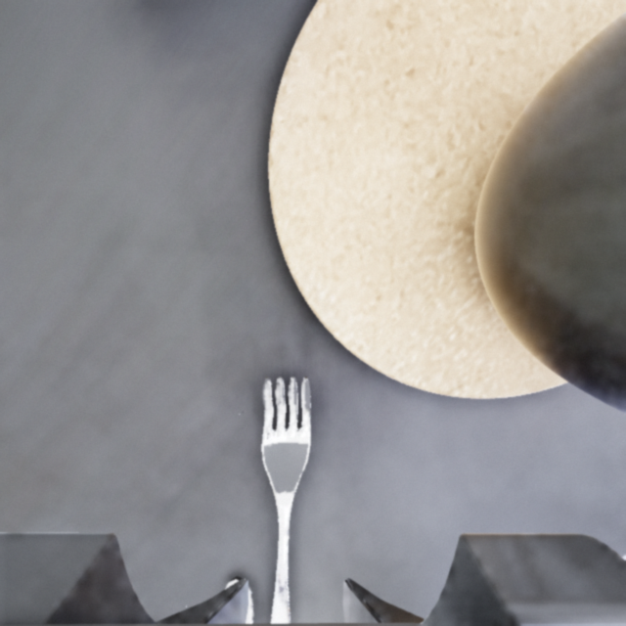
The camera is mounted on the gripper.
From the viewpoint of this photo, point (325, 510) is 16.3 centimeters away.
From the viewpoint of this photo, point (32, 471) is 15.4 centimeters away.
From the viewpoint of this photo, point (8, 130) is 12.4 centimeters away.
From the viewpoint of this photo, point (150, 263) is 13.6 centimeters away.
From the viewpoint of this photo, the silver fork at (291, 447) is 15.2 centimeters away.
